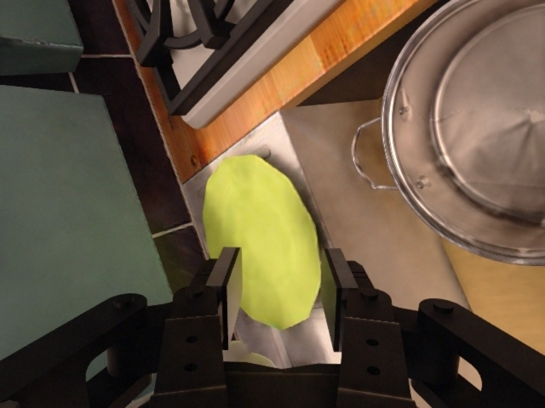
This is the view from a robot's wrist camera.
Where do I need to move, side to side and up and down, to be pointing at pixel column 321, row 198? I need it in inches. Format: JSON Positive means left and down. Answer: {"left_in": -0.8, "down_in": -0.7}
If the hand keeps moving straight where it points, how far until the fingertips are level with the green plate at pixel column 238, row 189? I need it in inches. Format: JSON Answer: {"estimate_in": 3.1}
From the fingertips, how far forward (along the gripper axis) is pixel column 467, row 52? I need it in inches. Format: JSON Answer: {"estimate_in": 1.4}
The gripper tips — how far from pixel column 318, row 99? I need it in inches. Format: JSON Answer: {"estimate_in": 4.1}
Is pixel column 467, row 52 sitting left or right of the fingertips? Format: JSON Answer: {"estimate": "right"}
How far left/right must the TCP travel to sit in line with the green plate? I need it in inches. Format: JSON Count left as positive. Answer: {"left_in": 1.0}
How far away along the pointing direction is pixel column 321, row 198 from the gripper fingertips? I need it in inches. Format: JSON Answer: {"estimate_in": 2.1}
